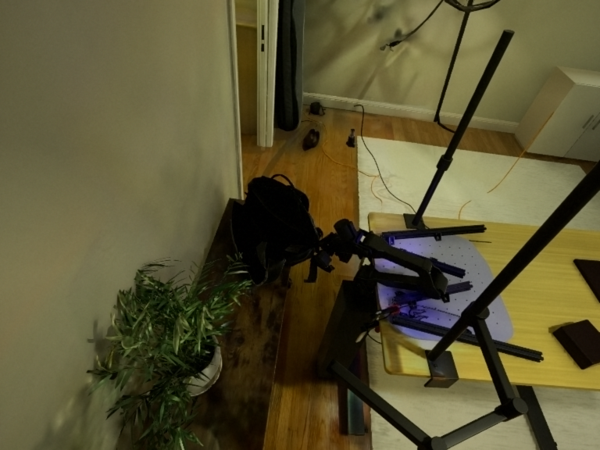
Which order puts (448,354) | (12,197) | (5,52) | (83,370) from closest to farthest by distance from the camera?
1. (5,52)
2. (12,197)
3. (83,370)
4. (448,354)

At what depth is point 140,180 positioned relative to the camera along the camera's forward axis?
2.568 ft

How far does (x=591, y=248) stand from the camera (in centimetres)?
138.2

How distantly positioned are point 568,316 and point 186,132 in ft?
4.73

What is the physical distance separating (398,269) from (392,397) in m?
0.95

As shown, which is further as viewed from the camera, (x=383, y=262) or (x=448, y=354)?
(x=383, y=262)

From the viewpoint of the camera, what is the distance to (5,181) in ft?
1.42

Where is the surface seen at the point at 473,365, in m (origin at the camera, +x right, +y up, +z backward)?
(0.536, -0.433, -1.010)

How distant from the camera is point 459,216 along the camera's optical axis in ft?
9.20

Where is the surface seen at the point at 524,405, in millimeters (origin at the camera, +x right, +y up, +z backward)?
(446, -359, -650)

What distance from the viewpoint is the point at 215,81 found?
1246 mm

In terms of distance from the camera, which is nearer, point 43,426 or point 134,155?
point 43,426

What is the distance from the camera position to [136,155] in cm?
74.9

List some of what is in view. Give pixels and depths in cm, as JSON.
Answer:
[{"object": "dark rectangular block", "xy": [580, 333], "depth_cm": 104.8}, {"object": "black bag", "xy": [276, 198], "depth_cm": 120.0}, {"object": "green plant", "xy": [195, 351], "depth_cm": 75.1}]

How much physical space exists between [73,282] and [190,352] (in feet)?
1.19

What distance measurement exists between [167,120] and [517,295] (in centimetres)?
131.0

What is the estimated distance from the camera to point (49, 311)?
0.55 metres

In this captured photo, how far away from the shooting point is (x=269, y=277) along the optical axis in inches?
46.59
